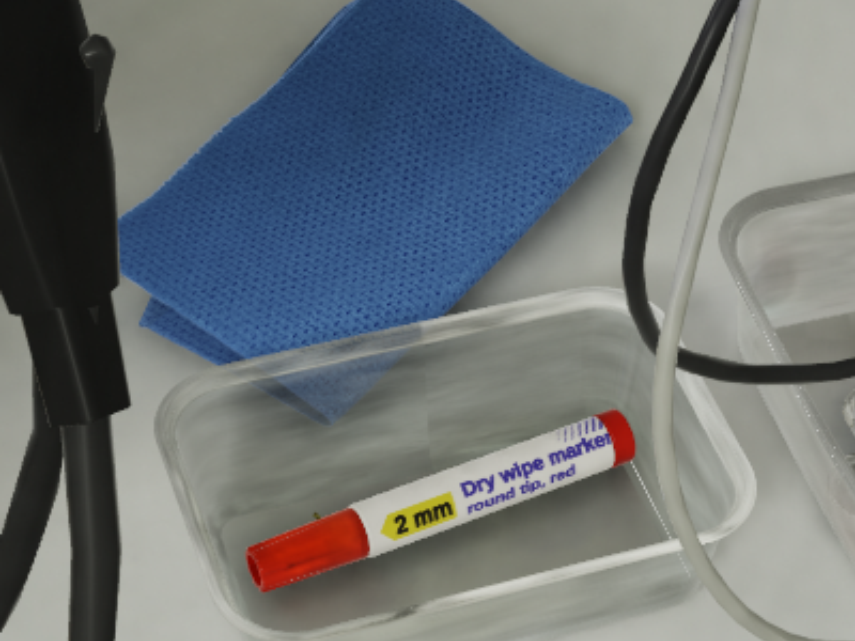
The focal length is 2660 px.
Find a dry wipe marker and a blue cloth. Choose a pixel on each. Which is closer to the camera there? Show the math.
Dry wipe marker: at (484, 479), depth ≈ 87.1 cm
Blue cloth: at (300, 184), depth ≈ 96.0 cm
Compare the depths: 87.1 < 96.0
Closer: dry wipe marker
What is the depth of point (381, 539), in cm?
85.6
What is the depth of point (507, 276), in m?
0.968
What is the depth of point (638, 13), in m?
1.084
